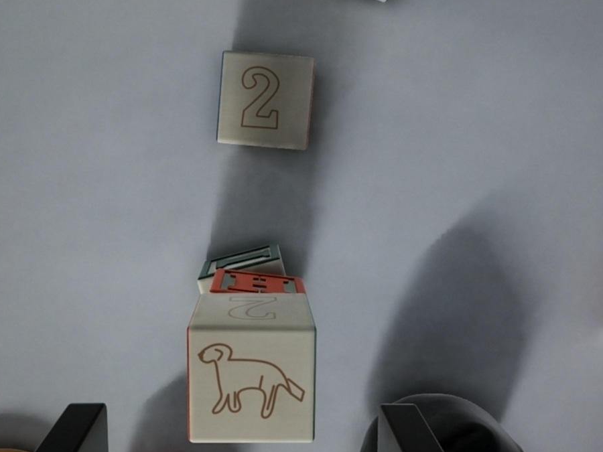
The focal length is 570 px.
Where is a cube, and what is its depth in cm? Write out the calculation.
Location: (267, 116)
Edge pixels: (219, 96), (311, 104)
Size in pixels = √((311 − 219)² + (104 − 96)²) = 92 px
True size ≈ 3.0 cm
Depth = focal length × true size ÷ size in pixels = 570 × 3.0 ÷ 92 = 18.6 cm
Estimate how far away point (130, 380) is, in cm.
23.2
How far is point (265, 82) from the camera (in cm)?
18.6
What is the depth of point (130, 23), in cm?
21.3
